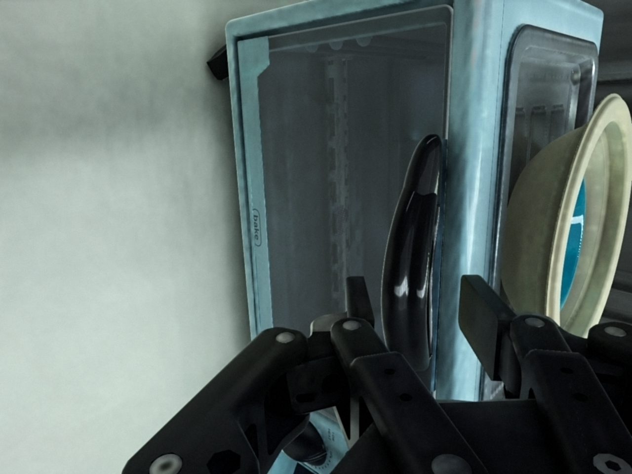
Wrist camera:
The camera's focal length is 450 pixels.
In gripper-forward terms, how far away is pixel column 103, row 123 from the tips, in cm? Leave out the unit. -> 12
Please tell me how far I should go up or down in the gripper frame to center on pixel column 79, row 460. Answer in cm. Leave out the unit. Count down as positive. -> 16
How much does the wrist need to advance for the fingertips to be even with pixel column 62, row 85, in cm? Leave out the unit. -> 11
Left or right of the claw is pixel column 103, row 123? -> left
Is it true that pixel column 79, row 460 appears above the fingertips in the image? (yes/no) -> no
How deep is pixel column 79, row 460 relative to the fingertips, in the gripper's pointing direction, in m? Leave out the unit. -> 0.08
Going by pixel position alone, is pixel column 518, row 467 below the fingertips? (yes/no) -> yes
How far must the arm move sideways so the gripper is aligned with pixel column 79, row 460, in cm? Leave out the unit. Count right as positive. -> -19
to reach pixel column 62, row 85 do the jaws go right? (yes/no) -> no
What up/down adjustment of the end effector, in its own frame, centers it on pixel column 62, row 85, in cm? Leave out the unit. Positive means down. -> -8
